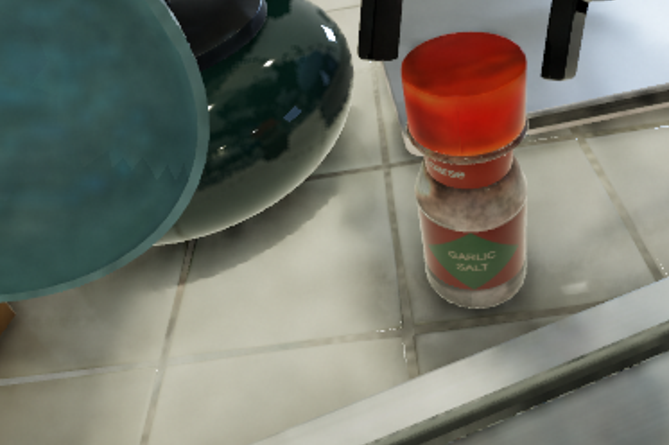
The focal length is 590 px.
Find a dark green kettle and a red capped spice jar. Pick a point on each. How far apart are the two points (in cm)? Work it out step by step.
Dark green kettle: at (304, 108), depth ≈ 29.3 cm
Red capped spice jar: at (470, 212), depth ≈ 22.2 cm
Gap in the image plane ≈ 8.1 cm
Depth gap = 29.3 - 22.2 = 7.1 cm
Distance = sqrt(gap in the image plane^2 + depth gap^2) = sqrt(8.1^2 + 7.1^2) = 10.8 cm
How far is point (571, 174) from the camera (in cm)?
31.5
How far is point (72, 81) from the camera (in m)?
0.111
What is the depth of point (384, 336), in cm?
25.8
